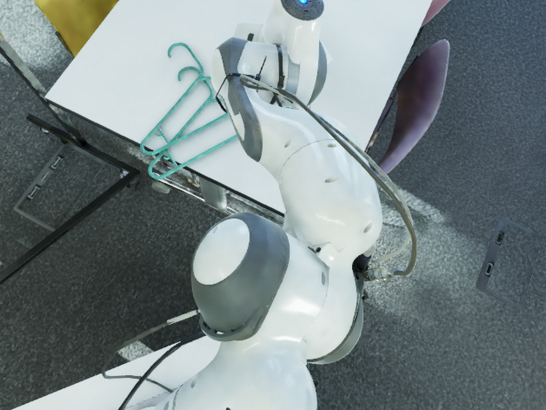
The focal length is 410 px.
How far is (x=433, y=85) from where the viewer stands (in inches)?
44.32

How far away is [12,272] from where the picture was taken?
142.3 cm

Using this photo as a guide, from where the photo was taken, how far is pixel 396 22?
113.9 cm

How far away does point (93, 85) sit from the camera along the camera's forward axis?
101.1 cm

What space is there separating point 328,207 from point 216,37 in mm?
825

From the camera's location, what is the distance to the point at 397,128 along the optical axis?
128.5cm

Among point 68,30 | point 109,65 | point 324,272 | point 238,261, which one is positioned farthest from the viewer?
point 68,30

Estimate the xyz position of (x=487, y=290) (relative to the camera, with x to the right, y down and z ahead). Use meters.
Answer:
(0.874, 0.348, 1.689)

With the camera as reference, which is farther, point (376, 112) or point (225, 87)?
point (376, 112)

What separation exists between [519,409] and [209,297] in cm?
170.2

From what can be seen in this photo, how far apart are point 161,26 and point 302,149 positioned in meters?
0.799

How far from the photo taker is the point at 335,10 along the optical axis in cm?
113.5

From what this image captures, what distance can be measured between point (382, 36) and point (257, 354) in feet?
3.294

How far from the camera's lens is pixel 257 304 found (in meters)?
0.355

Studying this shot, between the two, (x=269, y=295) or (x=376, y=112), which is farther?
(x=376, y=112)

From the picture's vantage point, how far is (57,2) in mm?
1142

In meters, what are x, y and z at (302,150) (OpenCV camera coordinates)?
(0.033, -0.061, 0.465)

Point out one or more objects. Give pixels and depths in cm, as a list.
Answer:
- green hanger (156, 151): 95.3 cm
- purple chair (412, 97): 122.9 cm
